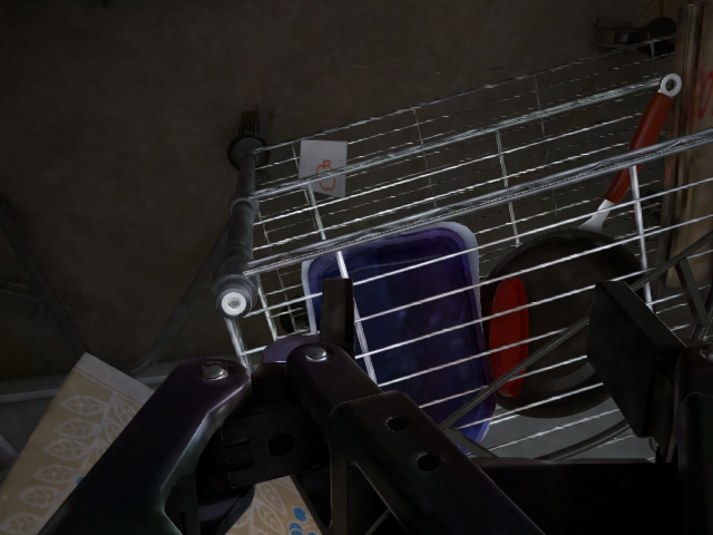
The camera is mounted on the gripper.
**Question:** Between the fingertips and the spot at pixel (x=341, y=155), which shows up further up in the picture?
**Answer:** the spot at pixel (x=341, y=155)

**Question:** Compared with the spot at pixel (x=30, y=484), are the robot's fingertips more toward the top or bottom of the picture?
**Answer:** top

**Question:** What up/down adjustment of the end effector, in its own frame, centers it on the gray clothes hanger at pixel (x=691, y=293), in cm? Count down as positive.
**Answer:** 14.3

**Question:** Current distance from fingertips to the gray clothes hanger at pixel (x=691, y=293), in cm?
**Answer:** 43.2

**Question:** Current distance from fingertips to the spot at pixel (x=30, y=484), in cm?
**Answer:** 28.6

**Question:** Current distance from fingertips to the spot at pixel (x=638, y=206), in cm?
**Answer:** 40.2

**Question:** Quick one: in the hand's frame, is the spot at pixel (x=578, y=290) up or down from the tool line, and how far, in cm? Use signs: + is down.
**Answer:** 14.0

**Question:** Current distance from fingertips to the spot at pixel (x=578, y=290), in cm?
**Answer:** 38.8

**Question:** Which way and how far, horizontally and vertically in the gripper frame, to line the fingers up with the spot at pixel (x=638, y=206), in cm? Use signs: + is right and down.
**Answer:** (19.9, 7.4)

